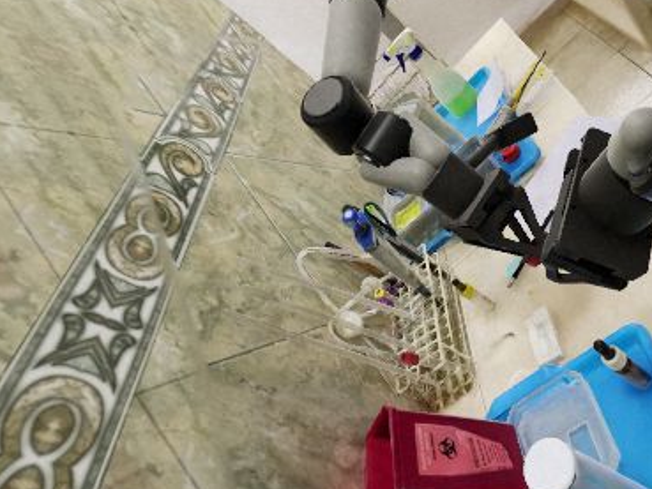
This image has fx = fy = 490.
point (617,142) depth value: 8.9 inches
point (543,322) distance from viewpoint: 22.3 inches
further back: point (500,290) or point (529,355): point (500,290)
